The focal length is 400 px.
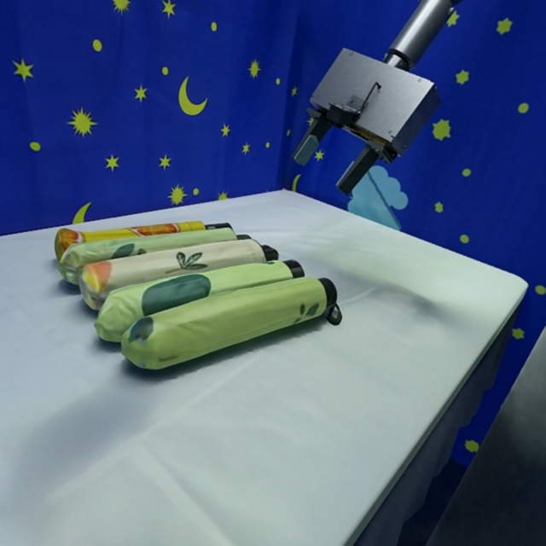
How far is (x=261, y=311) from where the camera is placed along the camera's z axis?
1.409 ft

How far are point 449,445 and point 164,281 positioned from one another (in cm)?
47.4

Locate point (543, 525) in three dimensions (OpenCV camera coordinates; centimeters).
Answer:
(23.1, 21.6, 34.4)

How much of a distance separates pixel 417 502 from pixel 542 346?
1.000 feet

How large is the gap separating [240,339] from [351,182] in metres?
0.262

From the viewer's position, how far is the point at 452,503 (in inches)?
18.19

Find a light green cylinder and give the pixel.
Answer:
(187, 323)

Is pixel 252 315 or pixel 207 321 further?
pixel 252 315

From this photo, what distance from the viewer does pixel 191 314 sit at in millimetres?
392

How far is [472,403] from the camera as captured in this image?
0.690m

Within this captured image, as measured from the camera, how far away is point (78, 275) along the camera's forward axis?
0.472 meters

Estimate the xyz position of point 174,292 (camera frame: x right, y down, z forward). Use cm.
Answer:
(-10.6, 2.1, 43.2)

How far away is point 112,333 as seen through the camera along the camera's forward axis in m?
0.396

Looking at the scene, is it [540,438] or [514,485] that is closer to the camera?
[540,438]

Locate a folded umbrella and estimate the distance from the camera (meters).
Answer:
(333,299), 0.508 meters

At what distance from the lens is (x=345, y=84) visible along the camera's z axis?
1.788ft

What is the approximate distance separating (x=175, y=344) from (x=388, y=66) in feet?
1.412

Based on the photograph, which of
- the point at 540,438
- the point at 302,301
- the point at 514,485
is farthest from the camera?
the point at 302,301

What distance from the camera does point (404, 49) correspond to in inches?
20.11
